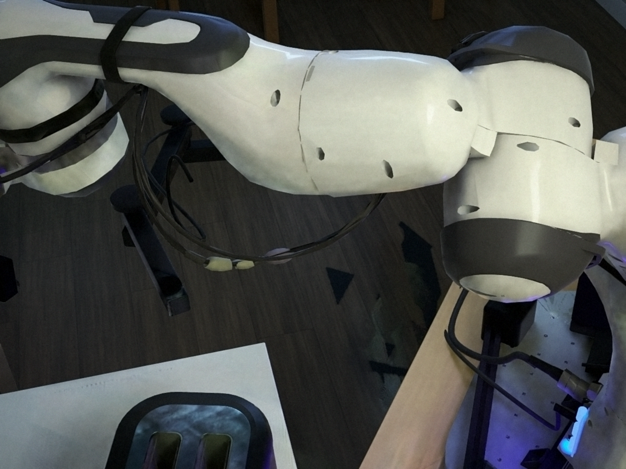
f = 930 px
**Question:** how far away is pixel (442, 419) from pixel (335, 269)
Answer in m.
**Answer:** 1.36 m.

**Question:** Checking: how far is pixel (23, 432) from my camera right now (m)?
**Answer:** 1.10 m.

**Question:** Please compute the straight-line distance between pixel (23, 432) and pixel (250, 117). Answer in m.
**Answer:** 0.61 m.

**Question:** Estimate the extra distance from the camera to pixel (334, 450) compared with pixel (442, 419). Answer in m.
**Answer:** 0.87 m.

